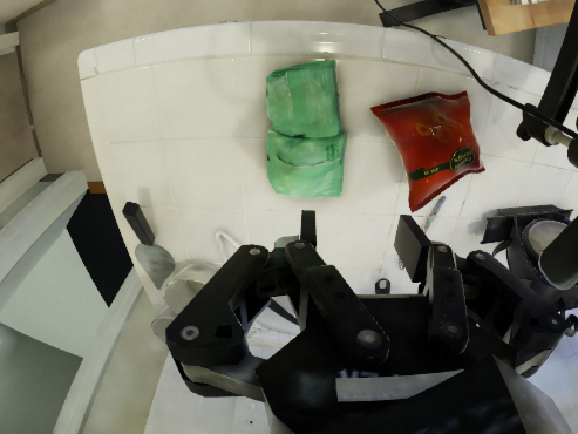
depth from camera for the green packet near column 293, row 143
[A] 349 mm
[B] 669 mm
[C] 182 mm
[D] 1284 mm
A
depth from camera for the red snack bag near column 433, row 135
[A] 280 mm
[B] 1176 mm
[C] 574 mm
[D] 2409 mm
A
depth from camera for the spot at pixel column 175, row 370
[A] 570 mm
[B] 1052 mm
A
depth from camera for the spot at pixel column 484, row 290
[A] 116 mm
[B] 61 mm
A
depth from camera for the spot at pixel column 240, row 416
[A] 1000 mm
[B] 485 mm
B
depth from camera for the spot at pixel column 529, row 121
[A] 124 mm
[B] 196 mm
B
